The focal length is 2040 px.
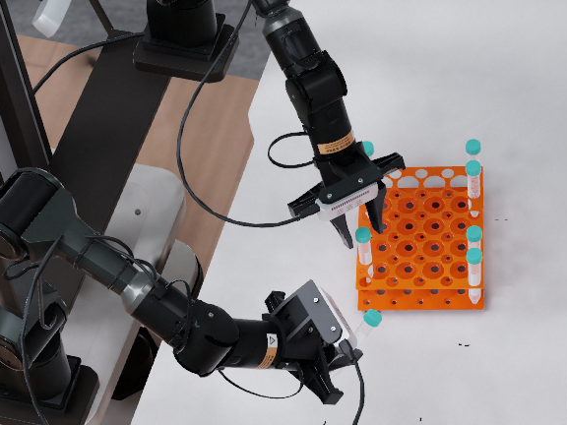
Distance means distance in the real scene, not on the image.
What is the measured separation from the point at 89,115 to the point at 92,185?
0.427 ft

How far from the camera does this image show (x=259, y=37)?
161.25 inches

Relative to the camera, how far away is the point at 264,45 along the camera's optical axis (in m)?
4.082

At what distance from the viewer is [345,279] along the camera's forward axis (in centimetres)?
280.4

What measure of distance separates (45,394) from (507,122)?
31.14 inches

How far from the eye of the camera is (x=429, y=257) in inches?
108.01

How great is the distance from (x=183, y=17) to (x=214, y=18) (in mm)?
59

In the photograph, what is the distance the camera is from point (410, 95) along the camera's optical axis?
2.990m

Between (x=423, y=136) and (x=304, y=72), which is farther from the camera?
(x=423, y=136)

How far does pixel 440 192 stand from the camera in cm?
280.7

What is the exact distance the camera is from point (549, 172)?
9.454ft

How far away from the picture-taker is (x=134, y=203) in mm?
3164

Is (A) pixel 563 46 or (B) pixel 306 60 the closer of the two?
(B) pixel 306 60

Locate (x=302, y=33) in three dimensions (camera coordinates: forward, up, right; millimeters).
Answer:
(2580, 226, 24)

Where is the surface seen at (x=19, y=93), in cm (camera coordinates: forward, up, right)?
(271.9, 15.8, -35.1)

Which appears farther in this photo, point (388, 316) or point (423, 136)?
point (423, 136)

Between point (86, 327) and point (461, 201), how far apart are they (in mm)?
599

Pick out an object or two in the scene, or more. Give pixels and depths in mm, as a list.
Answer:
- orange test tube rack (405, 216): 2788 mm
